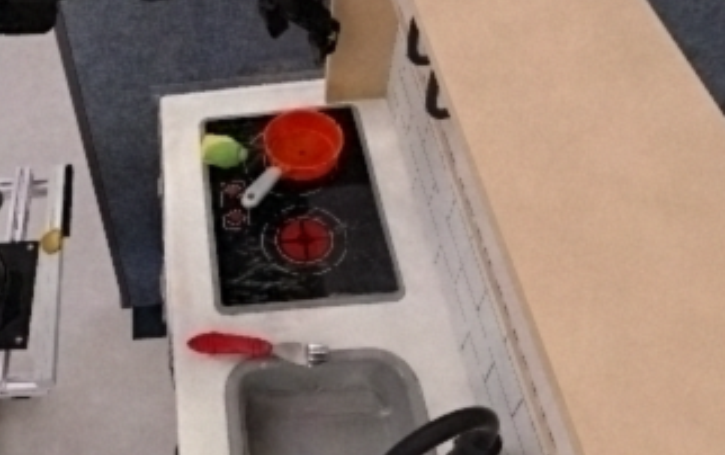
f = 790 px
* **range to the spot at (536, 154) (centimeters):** 37.8
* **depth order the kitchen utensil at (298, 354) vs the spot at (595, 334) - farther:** kitchen utensil at (298, 354)
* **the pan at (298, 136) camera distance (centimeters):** 94.8
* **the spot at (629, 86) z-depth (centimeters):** 40.8
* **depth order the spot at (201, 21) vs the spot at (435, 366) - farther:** spot at (201, 21)
